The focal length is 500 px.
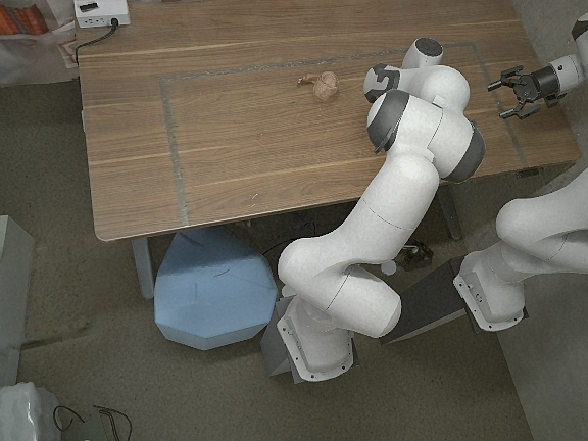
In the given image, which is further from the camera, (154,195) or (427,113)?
(154,195)

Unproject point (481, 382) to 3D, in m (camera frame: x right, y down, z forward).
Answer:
(0.819, 0.708, 2.138)

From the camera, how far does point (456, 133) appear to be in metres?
0.835

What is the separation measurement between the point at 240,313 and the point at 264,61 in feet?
2.682

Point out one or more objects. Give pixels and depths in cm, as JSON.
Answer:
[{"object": "light blue faceted block", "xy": [195, 274], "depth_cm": 172.1}, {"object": "brown wrap roll", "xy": [324, 93], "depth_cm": 147.1}]

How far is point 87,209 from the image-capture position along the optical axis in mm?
2210

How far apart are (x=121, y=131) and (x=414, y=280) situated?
4.726 feet

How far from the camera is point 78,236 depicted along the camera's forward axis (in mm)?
2164

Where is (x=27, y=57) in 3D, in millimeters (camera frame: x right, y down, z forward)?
(-817, -500, 1597)

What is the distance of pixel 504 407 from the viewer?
2111mm

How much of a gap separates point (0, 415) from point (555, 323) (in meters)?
1.920

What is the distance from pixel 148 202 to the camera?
133.8 cm

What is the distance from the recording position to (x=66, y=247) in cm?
214.2

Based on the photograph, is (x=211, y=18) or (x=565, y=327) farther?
(x=565, y=327)

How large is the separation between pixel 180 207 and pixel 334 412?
116.0 cm

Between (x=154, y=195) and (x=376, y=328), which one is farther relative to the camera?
(x=154, y=195)

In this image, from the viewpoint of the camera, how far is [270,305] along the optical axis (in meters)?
1.711

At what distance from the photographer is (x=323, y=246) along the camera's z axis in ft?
2.983
